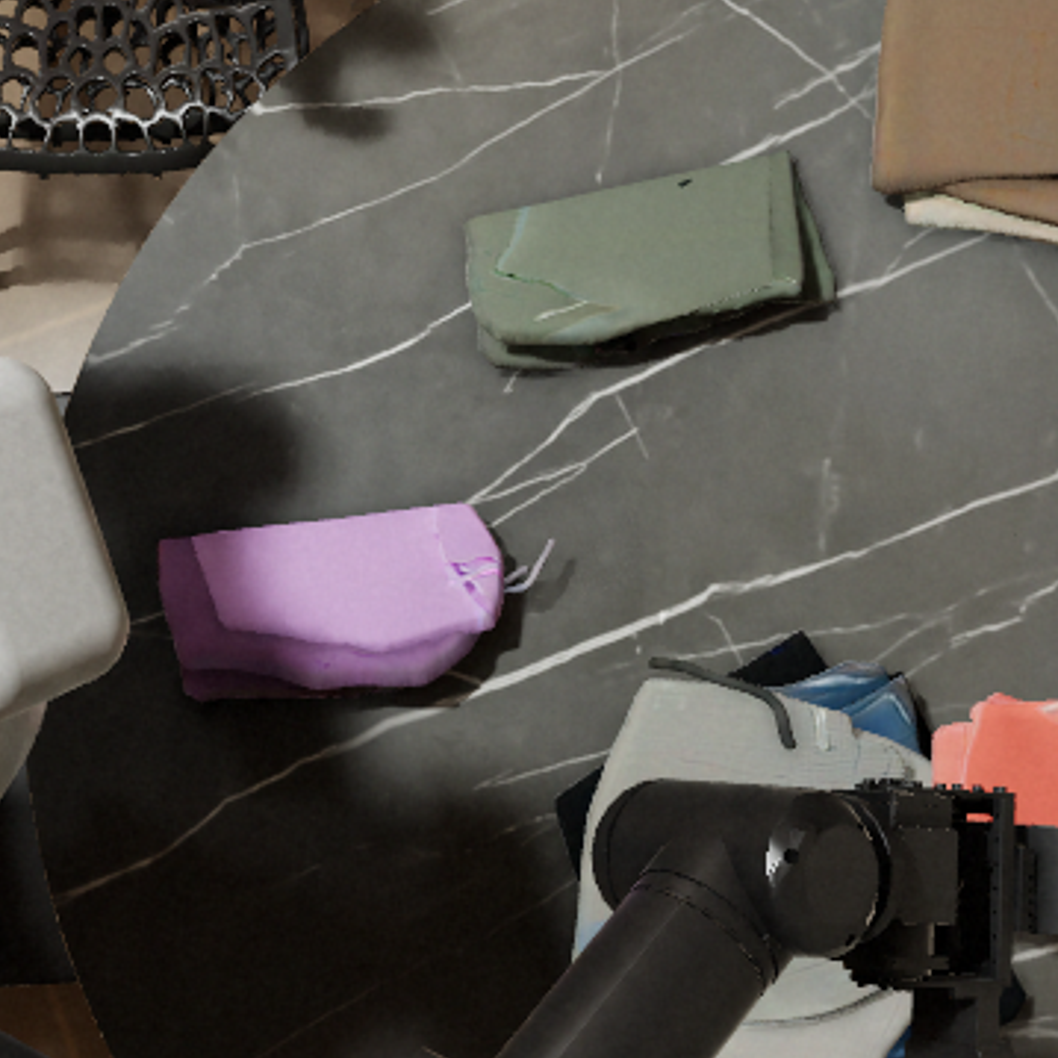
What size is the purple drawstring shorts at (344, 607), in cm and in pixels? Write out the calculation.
True span ≈ 26.9 cm
Edge pixels: (171, 628), (532, 585)
Apparent span = sqrt((532 - 171)^2 + (628 - 585)^2) = 364 px
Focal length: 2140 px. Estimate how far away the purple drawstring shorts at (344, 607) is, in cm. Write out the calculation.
Distance = focal length * true span / apparent span = 2140 * 26.9 / 364 = 158.1 cm
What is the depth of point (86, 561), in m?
0.955
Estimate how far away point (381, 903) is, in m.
1.595
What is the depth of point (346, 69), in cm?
168.3
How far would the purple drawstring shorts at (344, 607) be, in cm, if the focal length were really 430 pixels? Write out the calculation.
Distance = focal length * true span / apparent span = 430 * 26.9 / 364 = 31.8 cm
